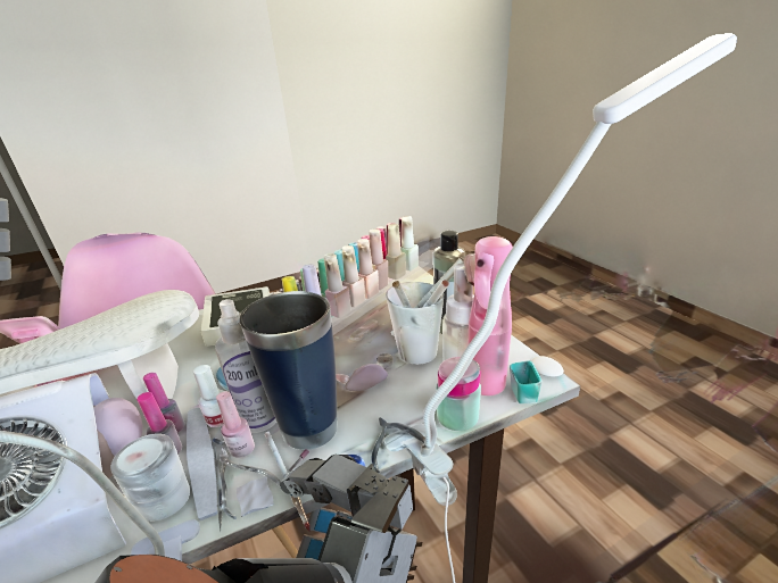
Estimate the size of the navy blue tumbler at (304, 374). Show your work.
True size ≈ 18.2 cm
Opposite edges: (277, 293), (327, 442)
Size in pixels = √((327 − 277)² + (442 − 293)²) = 157 px
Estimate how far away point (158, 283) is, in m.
1.11
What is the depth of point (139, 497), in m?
0.42
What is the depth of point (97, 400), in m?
0.53
